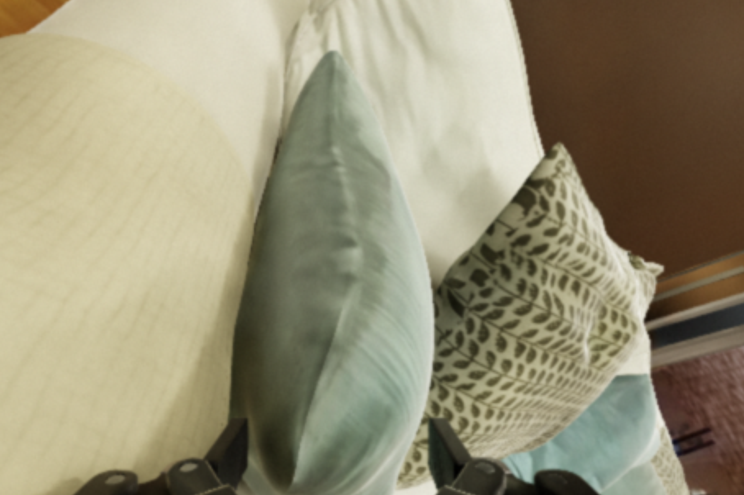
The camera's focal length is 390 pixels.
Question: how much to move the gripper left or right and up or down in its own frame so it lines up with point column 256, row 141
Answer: 67mm left / 169mm up

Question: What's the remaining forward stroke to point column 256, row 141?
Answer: 143mm

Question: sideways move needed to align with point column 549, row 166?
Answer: 217mm right

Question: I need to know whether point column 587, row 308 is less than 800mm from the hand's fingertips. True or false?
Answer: true

